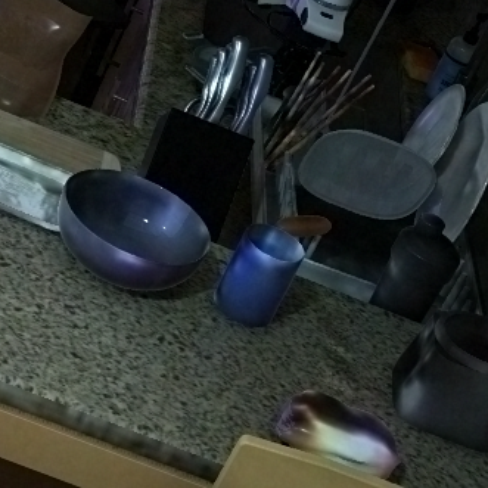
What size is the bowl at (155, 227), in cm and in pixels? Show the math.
Real size ≈ 19.9 cm
Edges: (60, 197), (199, 266)
Size in the image = √((199 - 60)² + (266 - 197)²) = 155 px
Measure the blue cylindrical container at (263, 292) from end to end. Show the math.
Real size ≈ 13.6 cm
Edges: (236, 321), (281, 230)
Size in the image = √((281 - 236)² + (321 - 230)²) = 102 px
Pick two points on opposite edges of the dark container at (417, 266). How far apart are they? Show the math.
Real size ≈ 9.1 cm
Edges: (391, 253), (449, 282)
Size in the image = √((449 - 391)² + (282 - 253)²) = 65 px
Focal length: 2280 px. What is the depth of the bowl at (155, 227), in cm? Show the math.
Distance = focal length · real size / size in the image = 2280 · 19.9 / 155 = 292.7 cm
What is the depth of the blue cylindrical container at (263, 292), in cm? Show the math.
Distance = focal length · real size / size in the image = 2280 · 13.6 / 102 = 304.0 cm
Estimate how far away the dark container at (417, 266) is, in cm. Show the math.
Distance = focal length · real size / size in the image = 2280 · 9.1 / 65 = 319.2 cm
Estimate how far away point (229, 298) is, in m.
2.984
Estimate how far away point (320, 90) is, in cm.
339.0
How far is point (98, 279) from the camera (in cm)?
294.1
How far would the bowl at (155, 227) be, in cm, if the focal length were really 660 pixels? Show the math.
Distance = focal length · real size / size in the image = 660 · 19.9 / 155 = 84.7 cm
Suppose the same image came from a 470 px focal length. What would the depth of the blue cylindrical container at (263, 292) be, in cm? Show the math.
Distance = focal length · real size / size in the image = 470 · 13.6 / 102 = 62.7 cm
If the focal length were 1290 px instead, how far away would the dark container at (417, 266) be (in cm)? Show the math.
Distance = focal length · real size / size in the image = 1290 · 9.1 / 65 = 180.6 cm
